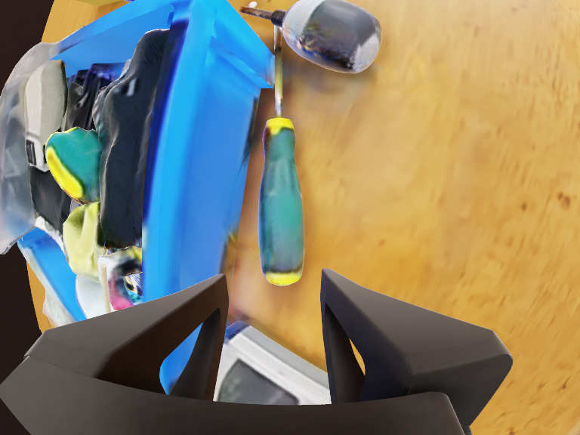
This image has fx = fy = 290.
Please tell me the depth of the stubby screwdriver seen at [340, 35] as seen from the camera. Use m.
0.108

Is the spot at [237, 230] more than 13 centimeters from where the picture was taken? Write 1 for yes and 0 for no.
1

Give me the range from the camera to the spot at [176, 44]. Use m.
0.088

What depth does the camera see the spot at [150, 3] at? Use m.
0.093

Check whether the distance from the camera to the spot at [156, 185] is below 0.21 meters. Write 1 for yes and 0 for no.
1

